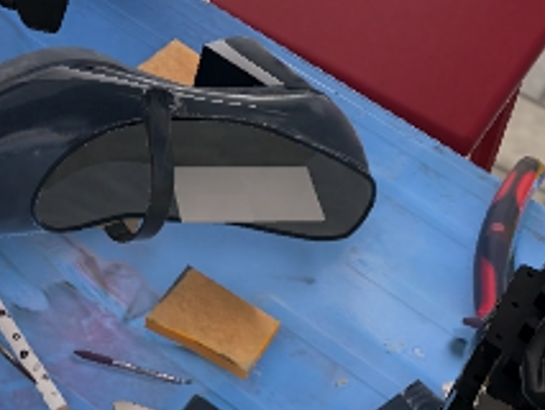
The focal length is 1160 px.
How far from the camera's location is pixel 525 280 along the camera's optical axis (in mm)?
371

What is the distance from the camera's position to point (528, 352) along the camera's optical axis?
1.017 ft

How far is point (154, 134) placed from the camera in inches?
20.73

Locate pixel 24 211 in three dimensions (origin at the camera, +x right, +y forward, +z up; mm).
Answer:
(-113, 521, -3)

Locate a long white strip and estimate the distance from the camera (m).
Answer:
[52,403], 0.507 m

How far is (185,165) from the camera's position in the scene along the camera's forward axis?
606 mm

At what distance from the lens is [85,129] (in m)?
0.520

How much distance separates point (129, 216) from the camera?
0.573 metres

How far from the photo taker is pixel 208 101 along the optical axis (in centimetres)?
55.4

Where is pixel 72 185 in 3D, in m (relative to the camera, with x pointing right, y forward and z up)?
(-0.102, 0.585, 0.010)

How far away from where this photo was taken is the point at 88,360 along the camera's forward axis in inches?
20.92
